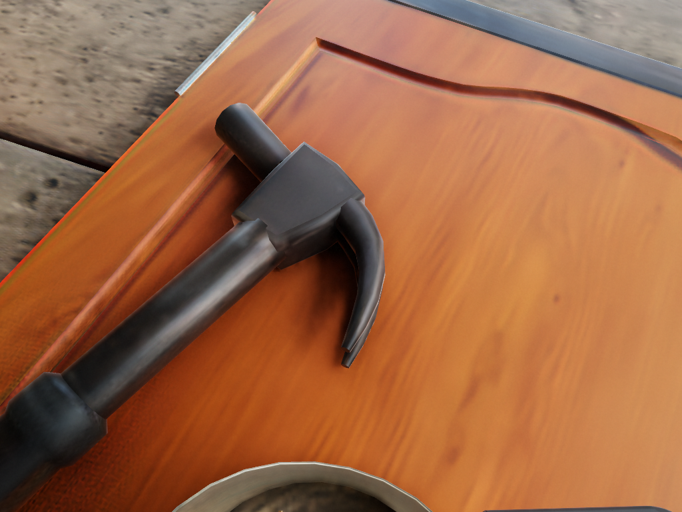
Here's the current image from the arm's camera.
The nearer to the camera, of point <397, 295> and point <129, 331>, is point <129, 331>.
The distance from the camera to point <171, 211> comes out to 26.3 cm.
Comparing point <451, 142> and point <431, 30>, the smaller distance from the camera belongs to point <451, 142>.
The distance between the lens and point <200, 163> is 27.5 cm.
